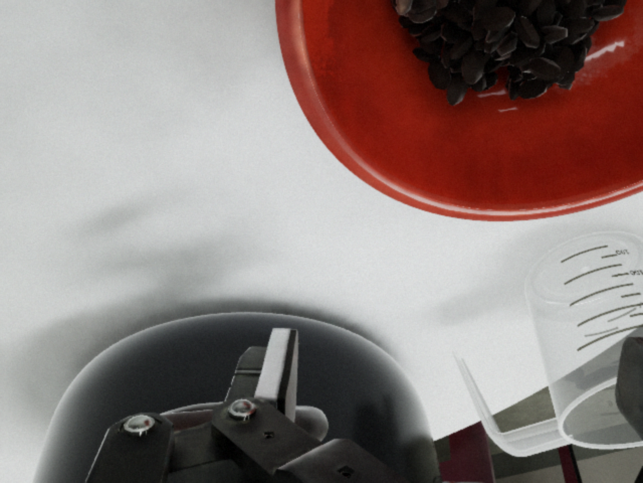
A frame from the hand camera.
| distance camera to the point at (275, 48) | 8in |
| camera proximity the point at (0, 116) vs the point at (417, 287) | the point at (0, 116) |
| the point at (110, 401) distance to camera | 11in |
